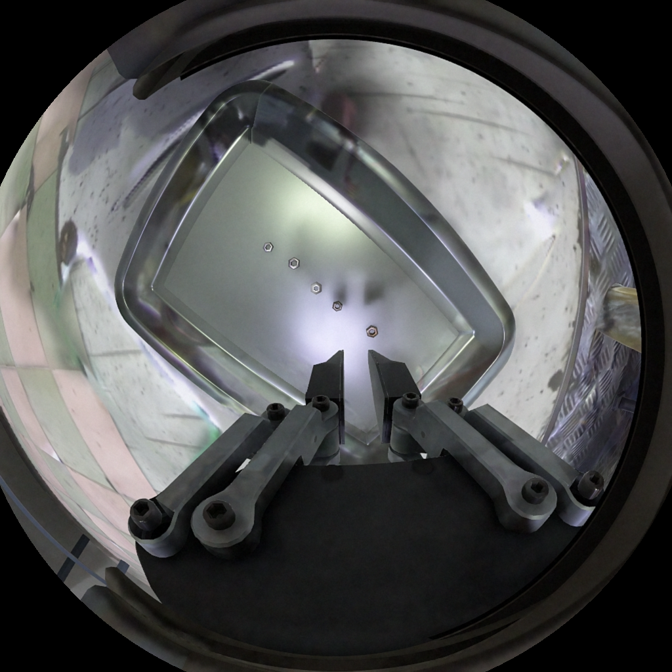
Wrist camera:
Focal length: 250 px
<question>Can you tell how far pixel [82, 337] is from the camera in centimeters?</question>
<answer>21.0 cm</answer>
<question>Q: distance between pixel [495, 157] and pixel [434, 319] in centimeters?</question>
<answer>15.5 cm</answer>
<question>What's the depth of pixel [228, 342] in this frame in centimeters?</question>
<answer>20.0 cm</answer>
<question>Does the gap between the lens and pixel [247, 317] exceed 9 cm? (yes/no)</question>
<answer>yes</answer>
